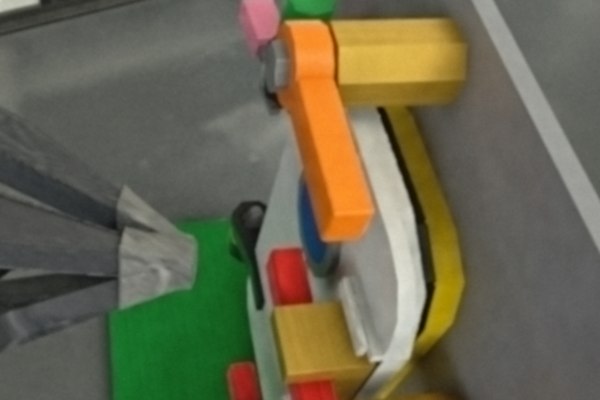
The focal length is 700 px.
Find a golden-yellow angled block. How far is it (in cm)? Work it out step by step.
Pixel: (306, 336)
Edge pixels: (277, 361), (353, 346)
Apparent span = sqrt((353 - 277)^2 + (361 - 346)^2) = 77 px
True span: about 1.9 cm
Distance = focal length * true span / apparent span = 700 * 1.9 / 77 = 17.3 cm
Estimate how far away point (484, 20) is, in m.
0.154
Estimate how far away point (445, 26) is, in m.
0.164
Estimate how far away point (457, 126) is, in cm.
16.7
